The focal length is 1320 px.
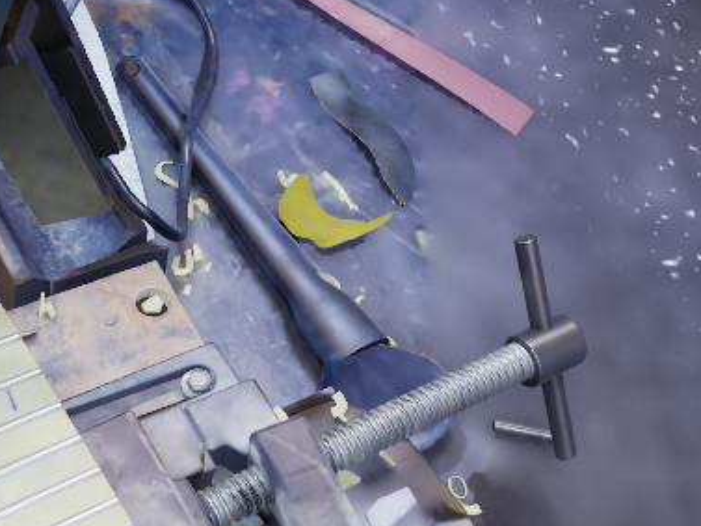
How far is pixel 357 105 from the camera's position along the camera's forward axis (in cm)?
65.8

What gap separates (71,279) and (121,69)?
5.70 inches

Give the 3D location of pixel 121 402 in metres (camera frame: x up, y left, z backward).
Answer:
(-0.052, 0.086, -0.496)

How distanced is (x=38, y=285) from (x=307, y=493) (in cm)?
14.7

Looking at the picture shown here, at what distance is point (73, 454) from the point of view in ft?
1.372

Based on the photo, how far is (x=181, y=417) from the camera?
1.543 ft

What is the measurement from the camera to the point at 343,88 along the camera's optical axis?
663mm

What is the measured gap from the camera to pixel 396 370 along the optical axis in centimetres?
55.6

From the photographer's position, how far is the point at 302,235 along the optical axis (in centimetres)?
60.6

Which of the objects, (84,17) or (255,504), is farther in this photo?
(84,17)

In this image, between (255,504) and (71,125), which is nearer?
(71,125)

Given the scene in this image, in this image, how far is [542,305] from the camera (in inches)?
19.96

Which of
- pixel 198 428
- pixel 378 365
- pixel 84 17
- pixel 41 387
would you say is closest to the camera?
pixel 41 387

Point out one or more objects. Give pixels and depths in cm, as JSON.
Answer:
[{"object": "pinkish-red sanding belt", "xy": [421, 58], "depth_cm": 68.3}]

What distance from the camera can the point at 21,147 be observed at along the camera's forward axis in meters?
0.391

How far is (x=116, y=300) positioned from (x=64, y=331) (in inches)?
0.97

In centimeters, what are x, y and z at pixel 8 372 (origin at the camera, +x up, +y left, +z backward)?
(-3.6, 11.1, -43.0)

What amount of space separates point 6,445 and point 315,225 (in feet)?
0.750
